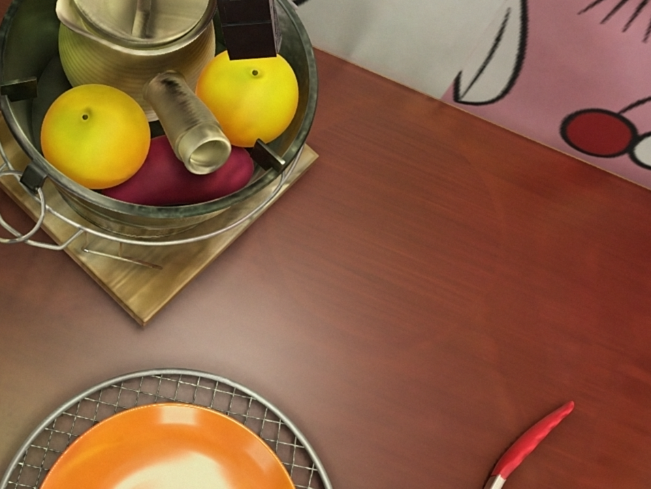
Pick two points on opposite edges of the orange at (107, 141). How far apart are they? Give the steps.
Real size ≈ 7.3 cm
Opposite edges: (51, 106), (142, 164)
Size in pixels = √((142 - 51)² + (164 - 106)²) = 108 px
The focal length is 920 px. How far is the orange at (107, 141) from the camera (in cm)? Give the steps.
Depth = focal length × real size / size in pixels = 920 × 7.3 / 108 = 62.2 cm
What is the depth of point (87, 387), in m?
0.717
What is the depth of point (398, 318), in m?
0.782
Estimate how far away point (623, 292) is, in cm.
82.7
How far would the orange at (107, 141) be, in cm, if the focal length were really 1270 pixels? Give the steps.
Depth = focal length × real size / size in pixels = 1270 × 7.3 / 108 = 85.8 cm
